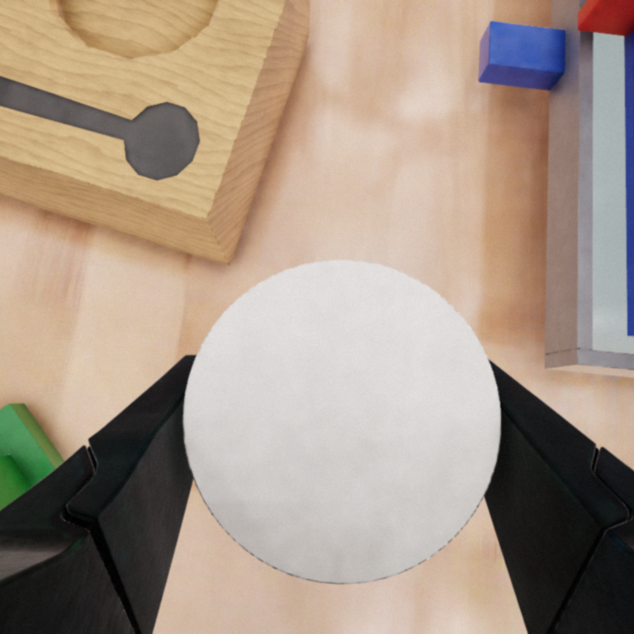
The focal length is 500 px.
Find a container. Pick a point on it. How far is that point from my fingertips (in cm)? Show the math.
Where the fingertips would meet: at (337, 376), depth ≈ 11.7 cm
Container: at (331, 455), depth ≈ 9.0 cm
Forward = object depth - fingertip depth = 9.0 - 11.7 = -2.7 cm
Right of the fingertips ≈ -0.2 cm
Down from the fingertips ≈ 1.1 cm
Distance = √(forward² + right² + down²) = √((-2.7)² + (-0.2)² + 1.1²) = 2.9 cm
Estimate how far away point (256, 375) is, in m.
0.093
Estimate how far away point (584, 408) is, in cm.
23.7
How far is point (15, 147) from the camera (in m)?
0.177
